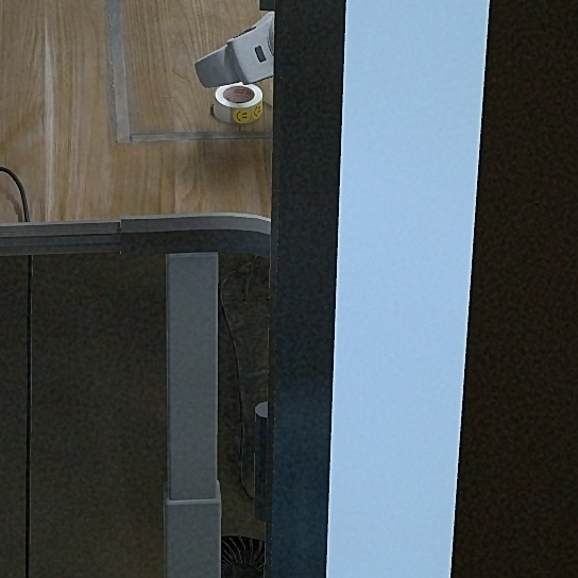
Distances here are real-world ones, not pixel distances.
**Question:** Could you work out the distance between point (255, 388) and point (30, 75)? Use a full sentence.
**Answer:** distance from point (255, 388) to point (30, 75) is roughly 3.3 feet

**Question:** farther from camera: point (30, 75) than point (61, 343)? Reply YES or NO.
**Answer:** NO

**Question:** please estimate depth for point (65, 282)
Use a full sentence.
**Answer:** By my estimate, point (65, 282) is 17.6 feet from the camera.

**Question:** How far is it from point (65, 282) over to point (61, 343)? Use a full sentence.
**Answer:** The real-world distance between point (65, 282) and point (61, 343) is approximately 0.6 feet.

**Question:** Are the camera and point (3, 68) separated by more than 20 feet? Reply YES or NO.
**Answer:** NO

